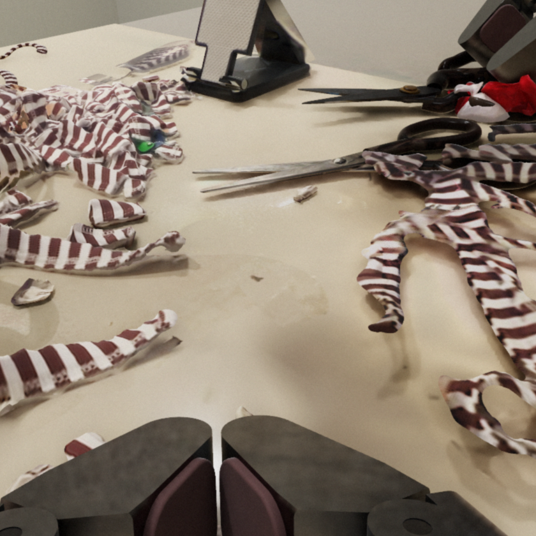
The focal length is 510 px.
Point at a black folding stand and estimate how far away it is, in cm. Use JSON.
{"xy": [228, 8], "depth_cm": 43.9}
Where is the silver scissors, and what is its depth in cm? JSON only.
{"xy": [351, 161], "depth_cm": 33.3}
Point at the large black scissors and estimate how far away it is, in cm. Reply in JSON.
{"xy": [468, 96], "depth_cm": 40.5}
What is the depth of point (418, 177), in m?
0.299
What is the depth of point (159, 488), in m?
0.110
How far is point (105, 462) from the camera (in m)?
0.121
